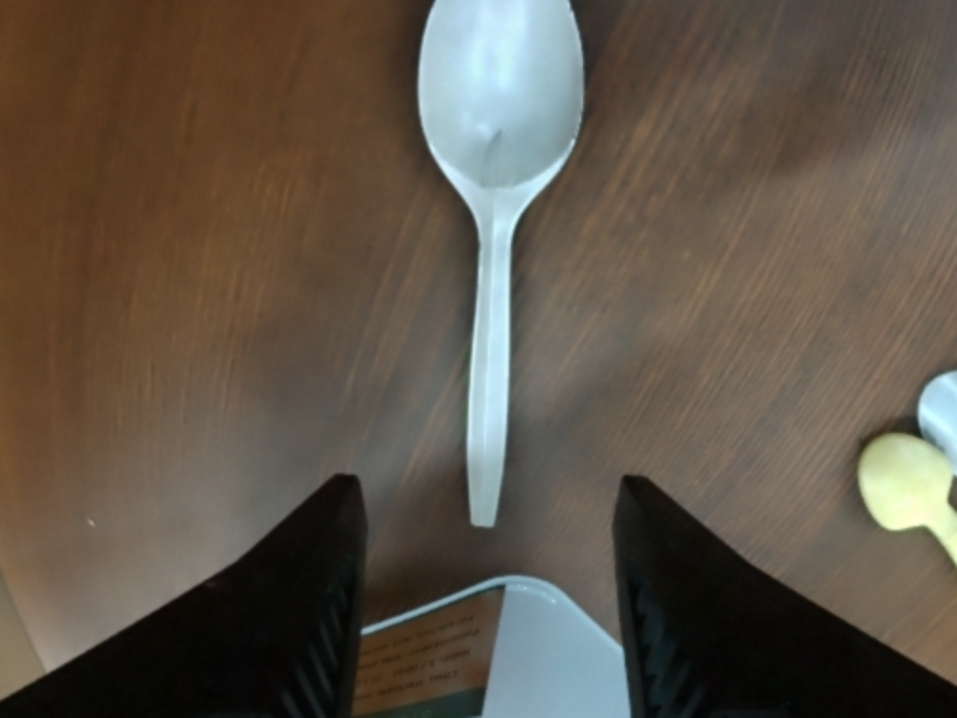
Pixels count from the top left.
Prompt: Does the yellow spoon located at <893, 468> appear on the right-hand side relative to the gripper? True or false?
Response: True.

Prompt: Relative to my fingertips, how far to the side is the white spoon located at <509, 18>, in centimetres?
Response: 0.4 centimetres to the right.

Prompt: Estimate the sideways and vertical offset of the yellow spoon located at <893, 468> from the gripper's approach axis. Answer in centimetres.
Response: 13.3 centimetres to the right / 3.4 centimetres down.

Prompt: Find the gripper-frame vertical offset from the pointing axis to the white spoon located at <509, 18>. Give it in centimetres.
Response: 8.1 centimetres up.

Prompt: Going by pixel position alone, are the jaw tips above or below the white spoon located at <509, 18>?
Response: Below.

